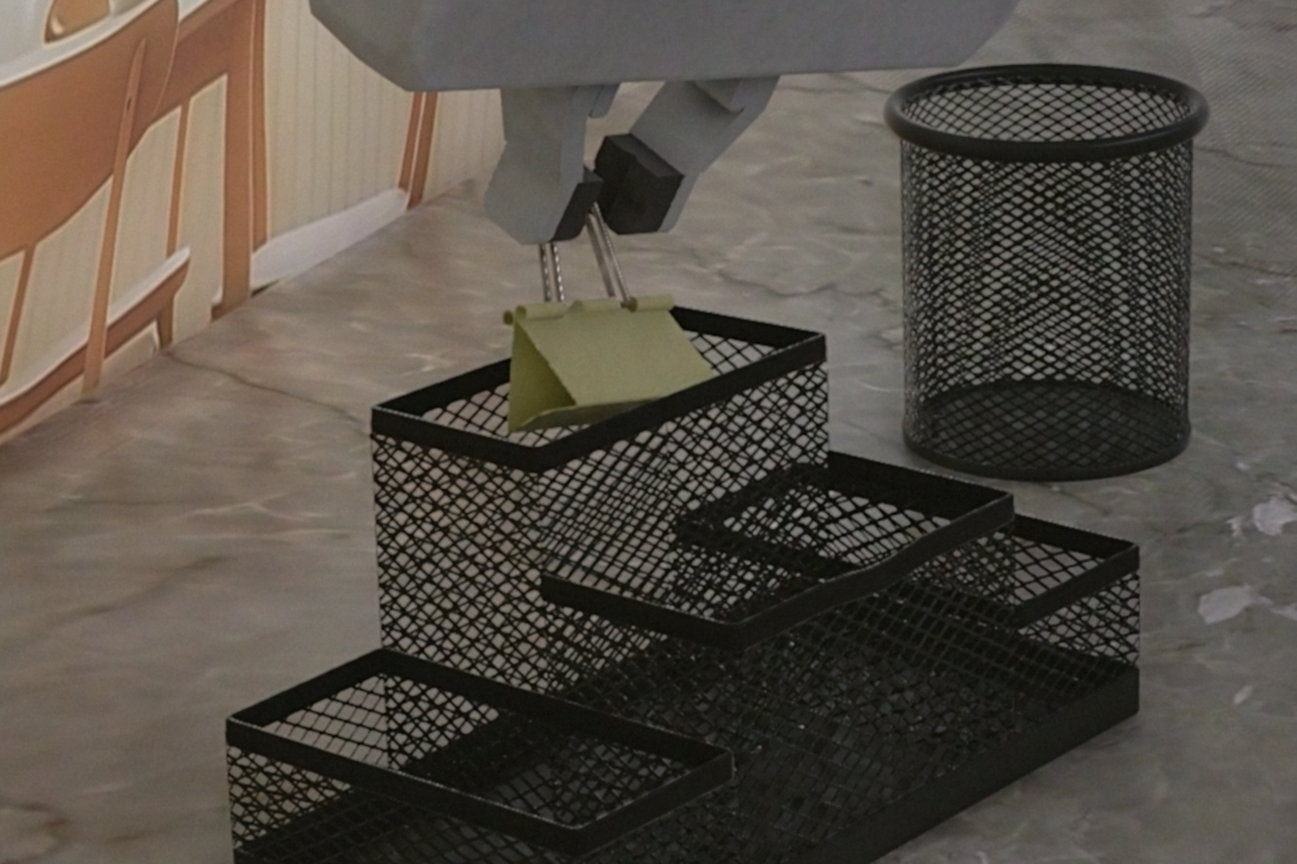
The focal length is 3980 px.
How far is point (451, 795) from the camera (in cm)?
80.3
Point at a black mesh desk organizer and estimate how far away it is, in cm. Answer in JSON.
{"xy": [909, 718], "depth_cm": 93.0}
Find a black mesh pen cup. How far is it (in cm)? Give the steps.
Location: (1029, 416)
Opposite edges: (901, 272), (1191, 272)
Size in the image = 1191 − 901 = 290 px
True size ≈ 7.9 cm
Depth = focal length × true size / size in the image = 3980 × 7.9 / 290 = 108.4 cm
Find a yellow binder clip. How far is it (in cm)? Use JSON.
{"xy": [608, 377], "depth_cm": 85.8}
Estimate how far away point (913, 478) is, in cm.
89.7
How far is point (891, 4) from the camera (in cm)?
87.5
